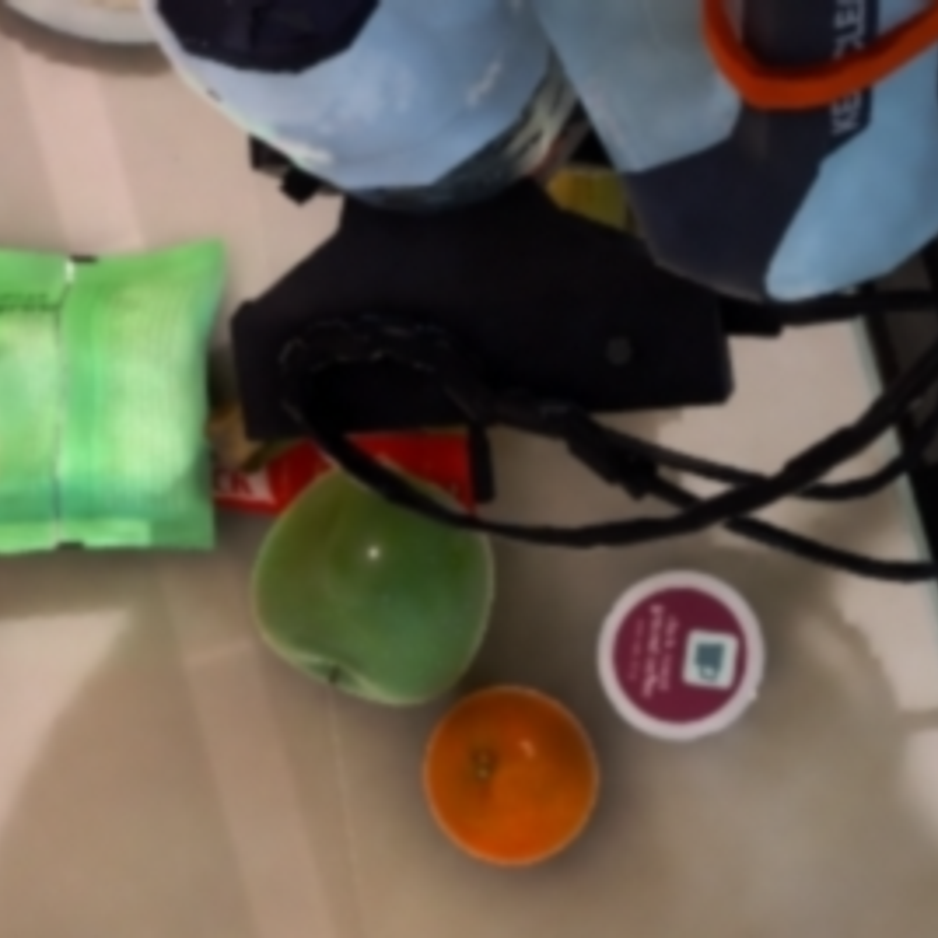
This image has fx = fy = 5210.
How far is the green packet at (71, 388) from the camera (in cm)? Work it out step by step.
True span ≈ 9.6 cm
Opposite edges: (71, 256), (71, 549)
Span in pixels = 549 − 256 = 293 px
Depth = focal length × true span ÷ span in pixels = 5210 × 9.6 ÷ 293 = 170.7 cm
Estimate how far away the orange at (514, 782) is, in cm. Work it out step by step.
True span ≈ 5.3 cm
Opposite edges: (471, 696), (550, 853)
Span in pixels = √((550 − 471)² + (853 − 696)²) = 176 px
Depth = focal length × true span ÷ span in pixels = 5210 × 5.3 ÷ 176 = 156.9 cm
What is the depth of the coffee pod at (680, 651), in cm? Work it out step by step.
True span ≈ 5.0 cm
Opposite edges: (680, 571), (680, 738)
Span in pixels = 738 − 571 = 167 px
Depth = focal length × true span ÷ span in pixels = 5210 × 5.0 ÷ 167 = 156.0 cm
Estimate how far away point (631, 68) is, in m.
1.264
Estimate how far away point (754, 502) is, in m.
1.337
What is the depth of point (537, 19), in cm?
134.8
